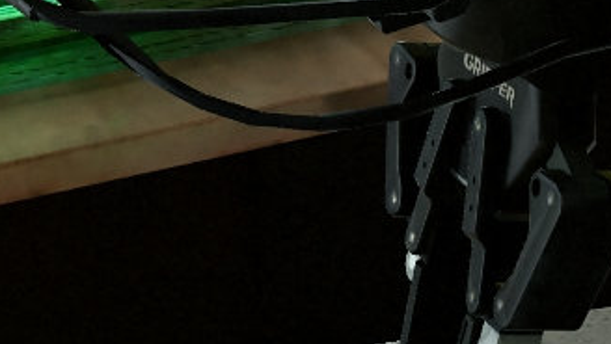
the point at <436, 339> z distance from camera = 1.23 meters.
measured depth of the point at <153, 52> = 1.69 meters.
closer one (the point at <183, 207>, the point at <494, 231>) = The point at <494, 231>.
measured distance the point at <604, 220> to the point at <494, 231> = 0.05 meters.
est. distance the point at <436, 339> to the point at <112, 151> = 0.42 meters.
